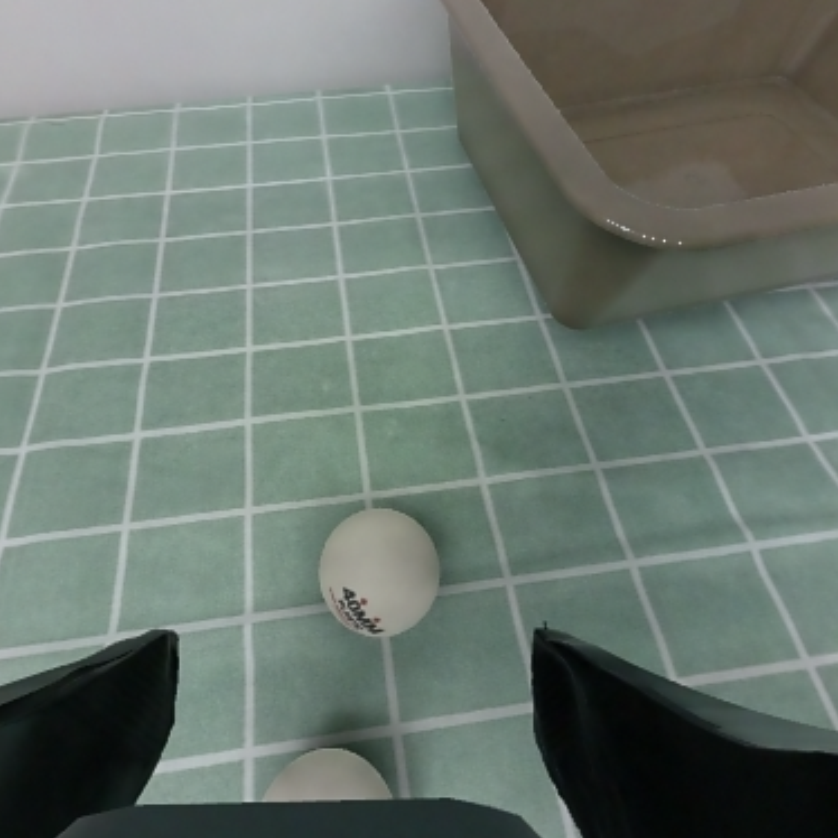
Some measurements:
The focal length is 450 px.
**Question:** How far would my fingertips travel in a straight line to get to the brown plastic bin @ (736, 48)?
**Answer:** 0.424 m.

**Question:** Do you know how far the fingertips are from the white table tennis ball @ (370, 559)?
**Answer:** 0.039 m.

**Question:** Is the spot at (341, 375) within 0.05 m of the gripper's line of approach? Answer yes or no.
**Answer:** No.

**Question:** Camera distance of the spot at (341, 375)?
**Answer:** 0.209 m.

**Question:** Is the spot at (415, 14) beyond where the jaws end up after a 0.077 m advance along their pointing direction? Answer yes or no.
**Answer:** Yes.

**Question:** For alignment with the spot at (415, 14), would you move the gripper left or right?
**Answer:** Right.

